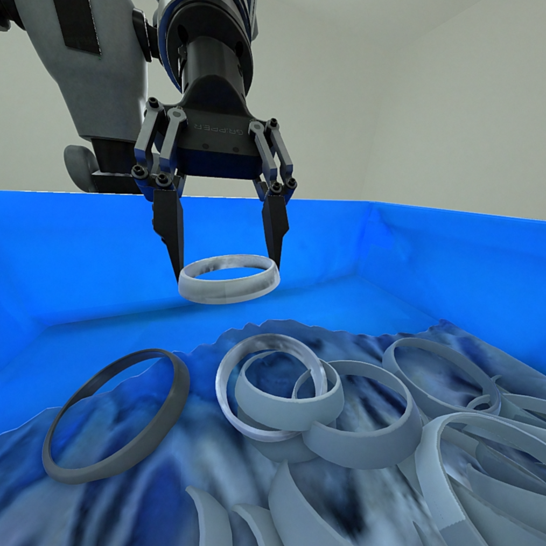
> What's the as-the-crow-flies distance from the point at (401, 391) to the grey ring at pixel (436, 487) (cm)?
4.0
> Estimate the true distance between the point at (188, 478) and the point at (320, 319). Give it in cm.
15.9
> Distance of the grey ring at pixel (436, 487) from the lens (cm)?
6.3
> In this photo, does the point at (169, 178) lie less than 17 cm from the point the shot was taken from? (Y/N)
Y
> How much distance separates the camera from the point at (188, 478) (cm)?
7.7
